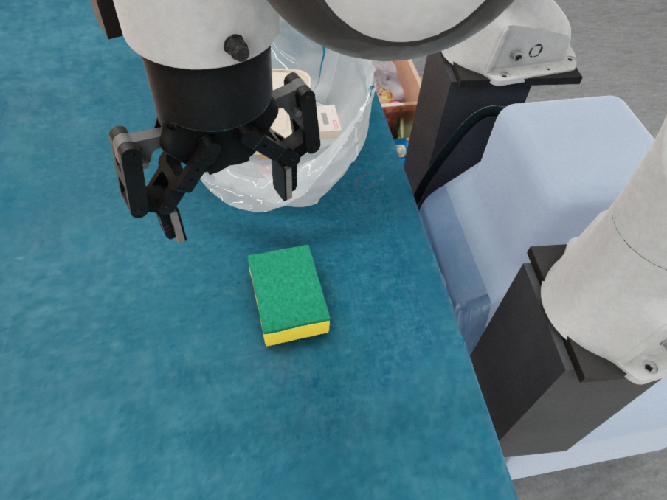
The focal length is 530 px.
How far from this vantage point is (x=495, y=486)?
486 millimetres

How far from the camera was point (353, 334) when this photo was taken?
57.4cm

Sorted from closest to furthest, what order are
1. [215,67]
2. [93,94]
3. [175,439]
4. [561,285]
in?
[215,67] < [175,439] < [561,285] < [93,94]

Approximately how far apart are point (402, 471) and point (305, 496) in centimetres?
9.2

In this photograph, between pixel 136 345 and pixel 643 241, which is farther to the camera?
pixel 136 345

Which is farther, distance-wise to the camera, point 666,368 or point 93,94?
point 93,94

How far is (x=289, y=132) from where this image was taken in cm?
69.5

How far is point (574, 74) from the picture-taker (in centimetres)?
86.8

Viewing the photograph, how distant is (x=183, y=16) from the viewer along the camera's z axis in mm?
256

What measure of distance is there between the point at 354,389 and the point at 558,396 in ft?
0.862

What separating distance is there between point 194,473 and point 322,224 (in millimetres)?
318

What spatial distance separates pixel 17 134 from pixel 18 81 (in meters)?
0.123

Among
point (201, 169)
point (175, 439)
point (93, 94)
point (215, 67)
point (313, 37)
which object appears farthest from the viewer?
point (93, 94)

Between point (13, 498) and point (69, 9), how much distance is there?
80.8 centimetres

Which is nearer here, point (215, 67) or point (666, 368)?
point (215, 67)

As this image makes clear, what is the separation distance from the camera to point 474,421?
20.56 inches

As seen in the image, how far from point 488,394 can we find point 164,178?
1.937ft

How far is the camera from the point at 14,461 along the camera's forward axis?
1.572 feet

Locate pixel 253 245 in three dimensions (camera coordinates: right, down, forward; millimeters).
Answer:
(-96, -5, 639)

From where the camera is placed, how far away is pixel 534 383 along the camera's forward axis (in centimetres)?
63.4

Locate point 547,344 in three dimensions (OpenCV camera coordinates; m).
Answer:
(0.241, 0.106, 0.598)

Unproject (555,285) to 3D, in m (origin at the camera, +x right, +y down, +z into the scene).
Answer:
(0.245, 0.040, 0.588)

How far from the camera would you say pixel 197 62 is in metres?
0.275
